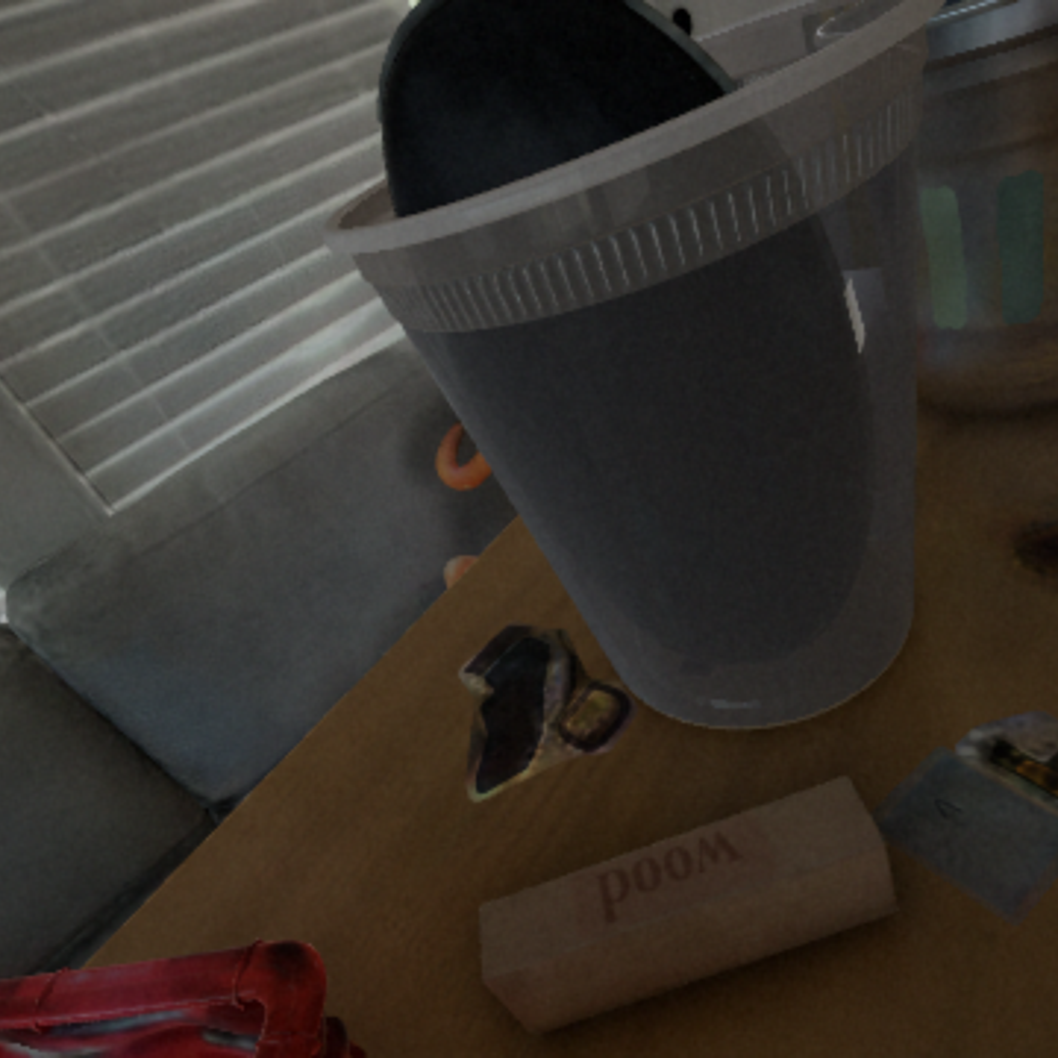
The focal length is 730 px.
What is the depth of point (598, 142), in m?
0.12
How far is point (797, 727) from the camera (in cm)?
18.0
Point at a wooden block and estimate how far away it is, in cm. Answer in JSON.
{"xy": [803, 891], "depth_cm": 13.1}
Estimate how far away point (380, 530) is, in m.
1.09
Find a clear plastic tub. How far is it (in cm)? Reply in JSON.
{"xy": [774, 368], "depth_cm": 11.9}
